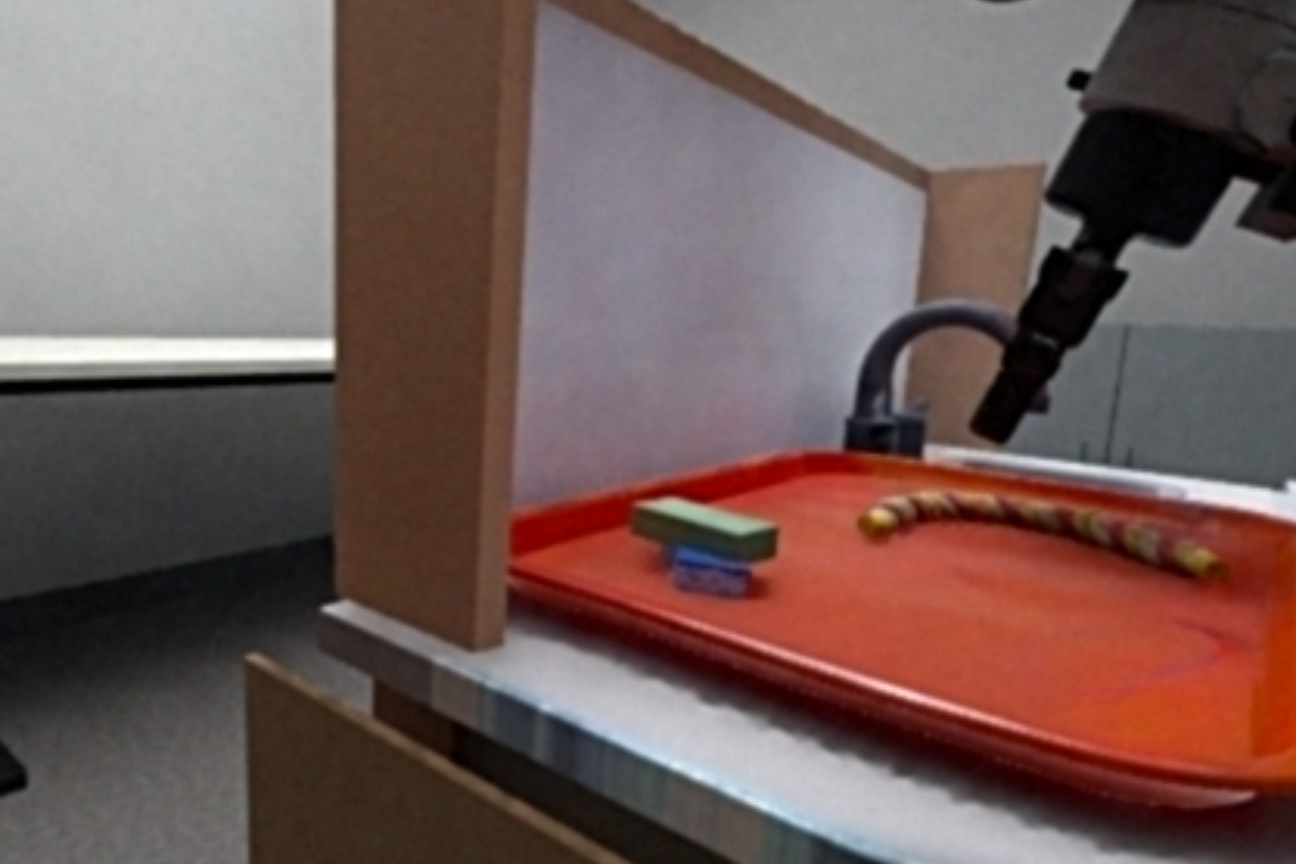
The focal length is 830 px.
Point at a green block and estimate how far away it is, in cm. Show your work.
Location: (735, 545)
Edges: (631, 512), (776, 548)
Span in the image = sqrt((776 - 631)^2 + (548 - 512)^2) = 149 px
True span ≈ 6.6 cm
Depth = focal length * true span / span in the image = 830 * 6.6 / 149 = 36.8 cm
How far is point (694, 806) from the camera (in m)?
0.214
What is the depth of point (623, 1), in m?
0.410
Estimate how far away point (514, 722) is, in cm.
25.4
